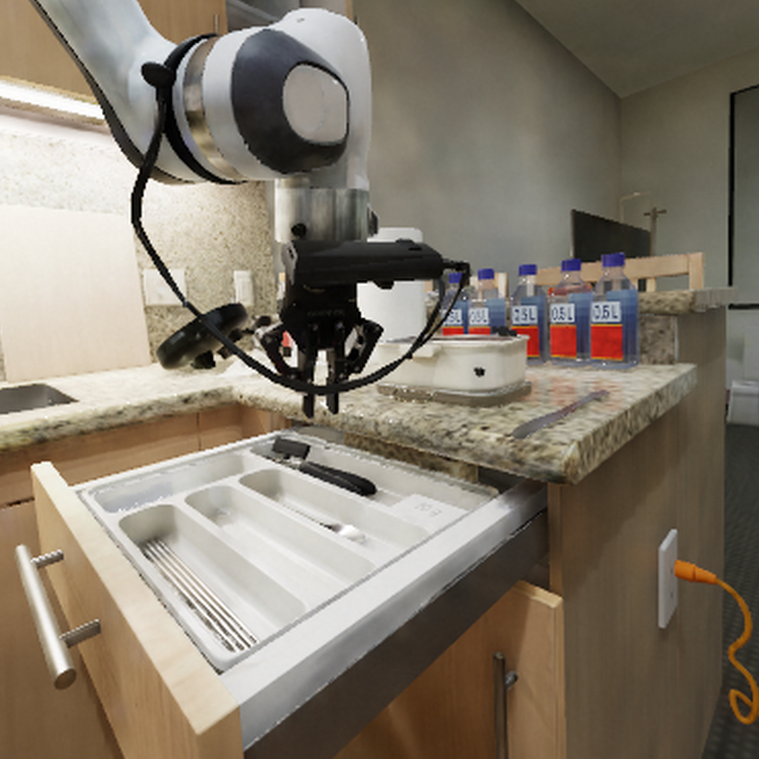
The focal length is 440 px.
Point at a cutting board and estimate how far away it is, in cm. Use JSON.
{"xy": [40, 275], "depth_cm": 105.4}
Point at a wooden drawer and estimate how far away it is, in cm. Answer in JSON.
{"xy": [204, 747], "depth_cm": 17.3}
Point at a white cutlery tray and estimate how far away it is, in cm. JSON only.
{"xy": [243, 513], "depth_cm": 48.8}
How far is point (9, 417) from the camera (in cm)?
60.8
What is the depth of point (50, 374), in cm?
104.2
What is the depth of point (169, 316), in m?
1.295
